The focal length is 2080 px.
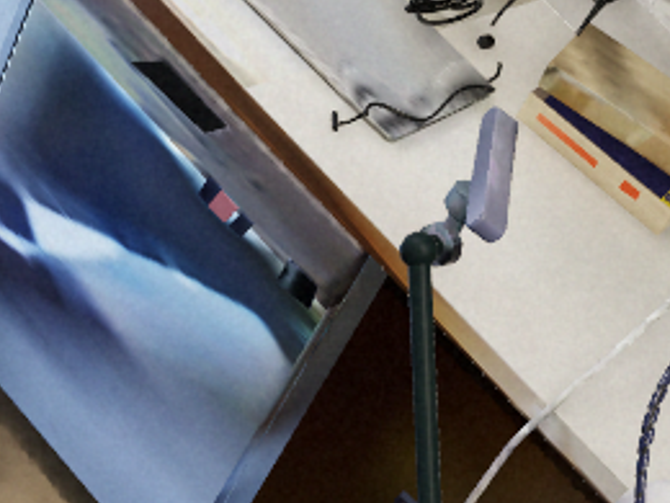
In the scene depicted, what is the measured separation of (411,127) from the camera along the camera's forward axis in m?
2.604

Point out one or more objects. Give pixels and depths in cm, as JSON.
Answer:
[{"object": "box", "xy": [648, 199], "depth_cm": 266.7}]

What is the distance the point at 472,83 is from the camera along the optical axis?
2.724 metres

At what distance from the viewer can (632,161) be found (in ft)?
8.833

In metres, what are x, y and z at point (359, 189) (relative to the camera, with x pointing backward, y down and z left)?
(-2.506, -0.074, -0.030)

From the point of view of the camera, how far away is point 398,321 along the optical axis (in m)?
2.514

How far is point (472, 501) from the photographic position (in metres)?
2.452

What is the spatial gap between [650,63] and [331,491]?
0.745 meters

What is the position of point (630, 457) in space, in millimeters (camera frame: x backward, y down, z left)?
(-2364, 236, -337)

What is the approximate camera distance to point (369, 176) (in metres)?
2.531

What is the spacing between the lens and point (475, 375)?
2455 millimetres

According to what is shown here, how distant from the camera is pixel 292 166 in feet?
8.315
